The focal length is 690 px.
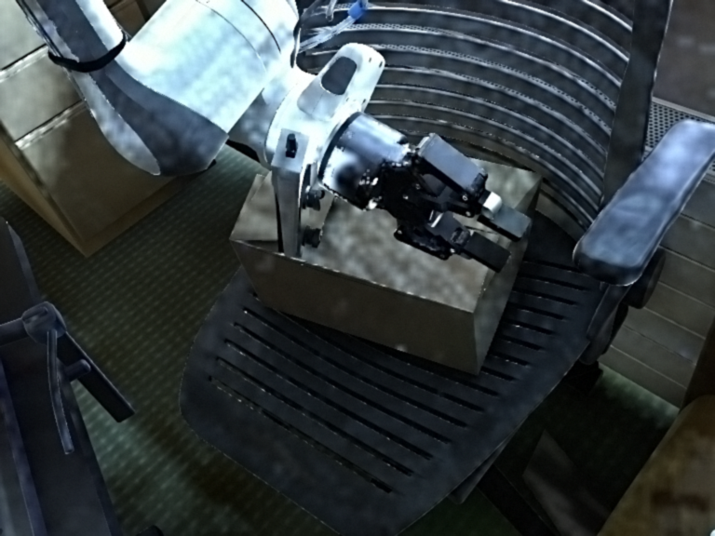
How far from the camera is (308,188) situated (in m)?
0.540

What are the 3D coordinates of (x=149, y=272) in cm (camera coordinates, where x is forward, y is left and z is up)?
(164.2, 49.8, -1.0)

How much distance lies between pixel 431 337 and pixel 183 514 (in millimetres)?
706

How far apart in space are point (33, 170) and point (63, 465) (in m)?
1.197

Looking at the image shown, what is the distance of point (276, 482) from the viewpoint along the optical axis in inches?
30.13

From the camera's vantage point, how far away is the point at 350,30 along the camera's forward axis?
2.781 ft

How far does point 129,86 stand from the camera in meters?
0.461

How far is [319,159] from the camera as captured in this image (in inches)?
23.05

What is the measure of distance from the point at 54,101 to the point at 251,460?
3.364 feet

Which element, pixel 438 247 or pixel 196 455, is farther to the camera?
pixel 196 455

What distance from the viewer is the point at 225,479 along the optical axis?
1258 millimetres

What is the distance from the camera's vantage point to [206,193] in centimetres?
179.6

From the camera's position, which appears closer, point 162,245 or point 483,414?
point 483,414

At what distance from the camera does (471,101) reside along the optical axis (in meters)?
0.843

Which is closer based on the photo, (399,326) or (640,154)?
(640,154)

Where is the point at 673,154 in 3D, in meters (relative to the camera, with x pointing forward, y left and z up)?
(0.614, -0.283, 0.102)

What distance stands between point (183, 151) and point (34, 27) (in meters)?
0.123
